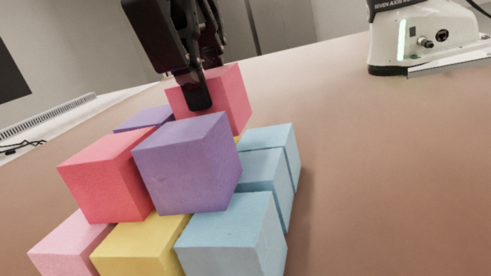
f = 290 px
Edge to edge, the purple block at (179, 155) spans 0.082 m.
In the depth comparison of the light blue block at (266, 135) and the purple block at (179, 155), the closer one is the purple block.
